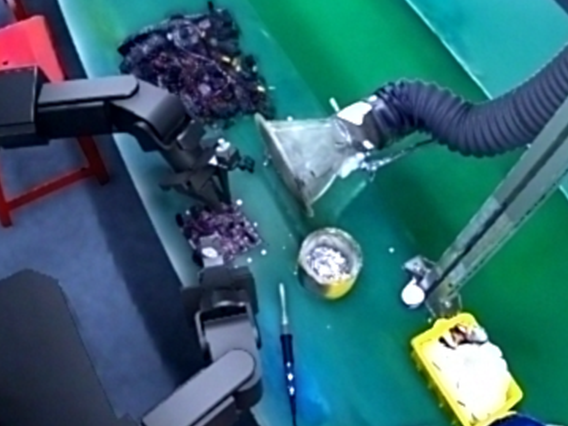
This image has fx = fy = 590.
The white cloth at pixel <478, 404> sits 30.5 inches from the camera.
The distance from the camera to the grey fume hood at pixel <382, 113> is 33.3 inches.
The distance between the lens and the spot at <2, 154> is 71.4 inches.
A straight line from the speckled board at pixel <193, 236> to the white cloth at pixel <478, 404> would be 19.4 inches long.
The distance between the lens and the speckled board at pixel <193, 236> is 36.0 inches.
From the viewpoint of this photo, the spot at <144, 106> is 31.5 inches away.
